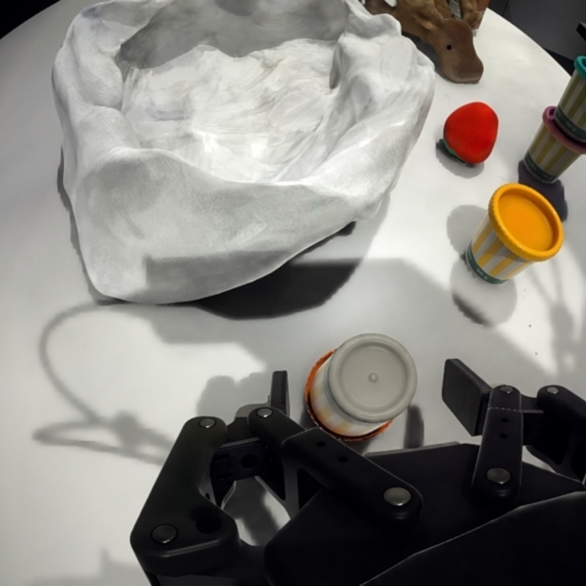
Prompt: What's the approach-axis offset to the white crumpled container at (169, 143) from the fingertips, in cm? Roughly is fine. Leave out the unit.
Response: 11

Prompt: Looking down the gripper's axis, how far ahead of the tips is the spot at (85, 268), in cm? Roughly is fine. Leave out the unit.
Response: 6

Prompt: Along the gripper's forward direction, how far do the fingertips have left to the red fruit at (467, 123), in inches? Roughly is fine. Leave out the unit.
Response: 4

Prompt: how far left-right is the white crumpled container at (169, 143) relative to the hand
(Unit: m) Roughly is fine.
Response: left: 0.13

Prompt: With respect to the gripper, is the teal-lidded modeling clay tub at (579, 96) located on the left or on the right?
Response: right

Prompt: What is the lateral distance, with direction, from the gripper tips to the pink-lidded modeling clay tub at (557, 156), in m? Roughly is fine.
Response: right: 0.18

